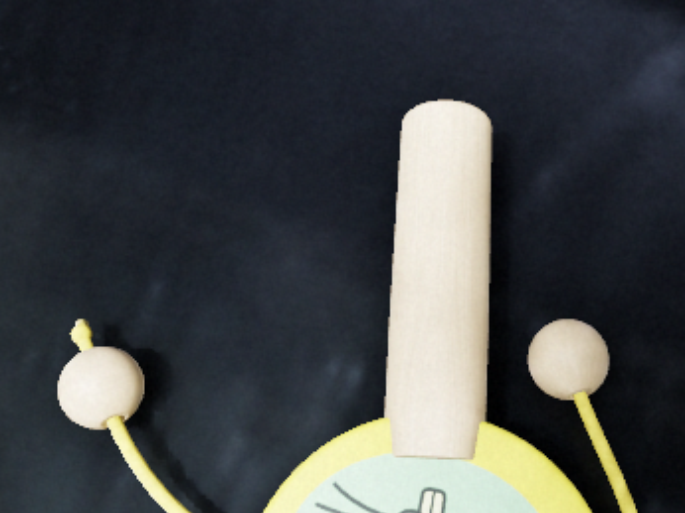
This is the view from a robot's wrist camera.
What distance is the surface at (x=363, y=434) from the camera at, in m?
Answer:
0.12
depth from camera for the surface at (x=133, y=48)
Report lengths in m.
Answer:
0.17
I want to know how far the surface at (x=301, y=173) is from the camera. Report lengths in m.
Answer:
0.16
At what distance from the camera does the surface at (x=410, y=147) appear, in m?
Answer:
0.14
Estimate the real-world distance between the surface at (x=133, y=48) and the surface at (x=236, y=252). Report lengths in m.
Answer:
0.05
So how far away from us is the surface at (x=658, y=173) in this picture, in m?
Answer:
0.15
camera to the surface at (x=236, y=252) distance pls
Report lengths in m.
Answer:
0.15
From this vantage point, how far off is the surface at (x=670, y=311), in m?
Answer:
0.14
